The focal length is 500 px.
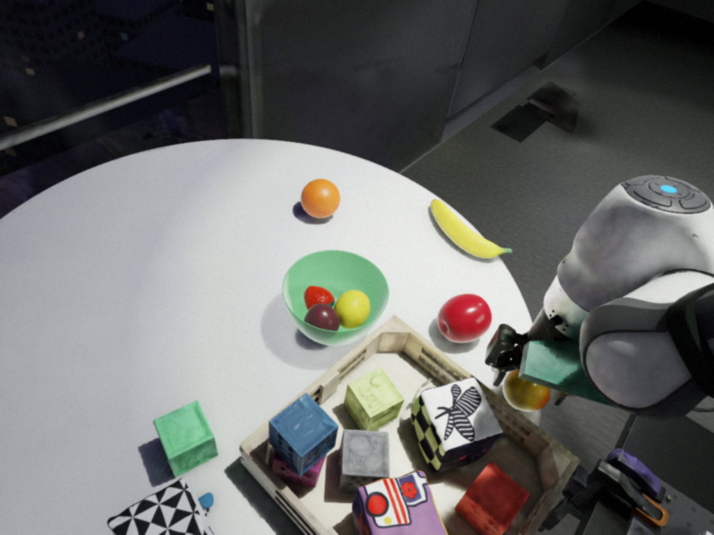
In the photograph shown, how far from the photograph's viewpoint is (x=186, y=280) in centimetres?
79.7

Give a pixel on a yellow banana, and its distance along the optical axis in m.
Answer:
(473, 246), 0.887 m

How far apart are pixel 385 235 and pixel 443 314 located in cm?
23.0

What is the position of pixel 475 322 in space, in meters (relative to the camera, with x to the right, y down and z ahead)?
(0.172, 0.079, 0.724)

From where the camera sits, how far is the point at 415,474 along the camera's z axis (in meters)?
0.55

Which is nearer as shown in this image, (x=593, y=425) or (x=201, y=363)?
(x=201, y=363)

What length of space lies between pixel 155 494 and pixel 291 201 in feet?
1.90

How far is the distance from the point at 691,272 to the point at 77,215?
2.919ft

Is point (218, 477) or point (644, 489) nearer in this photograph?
point (218, 477)

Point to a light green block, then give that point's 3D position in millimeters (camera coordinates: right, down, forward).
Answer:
[385, 400], at (36, 167, 631)

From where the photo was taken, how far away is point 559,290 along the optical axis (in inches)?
20.93

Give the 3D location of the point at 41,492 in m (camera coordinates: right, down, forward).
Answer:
(-0.357, 0.254, 0.567)

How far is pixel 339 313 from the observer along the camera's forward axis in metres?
0.73

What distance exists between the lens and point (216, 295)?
0.78 meters

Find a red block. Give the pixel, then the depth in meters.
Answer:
(486, 508), 0.554 meters

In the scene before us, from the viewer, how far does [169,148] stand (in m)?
1.02

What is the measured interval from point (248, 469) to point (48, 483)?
225 millimetres

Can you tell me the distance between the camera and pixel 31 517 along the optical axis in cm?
54.9

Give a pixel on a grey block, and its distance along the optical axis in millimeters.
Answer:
(353,468), 568 millimeters

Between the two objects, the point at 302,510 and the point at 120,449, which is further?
the point at 120,449

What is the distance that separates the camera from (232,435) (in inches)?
25.00
